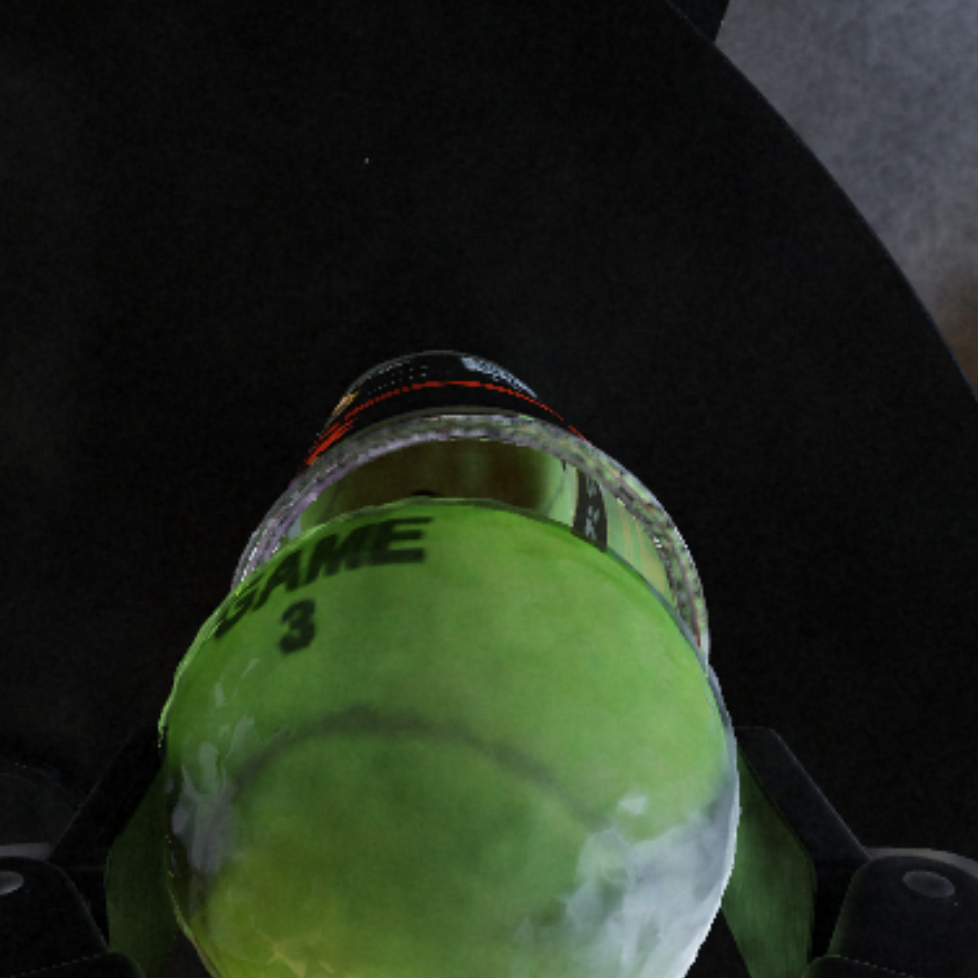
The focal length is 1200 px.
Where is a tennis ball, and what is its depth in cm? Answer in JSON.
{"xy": [444, 763], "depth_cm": 11.2}
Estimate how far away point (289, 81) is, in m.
0.372
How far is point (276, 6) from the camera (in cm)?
36.7
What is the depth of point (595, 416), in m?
0.396
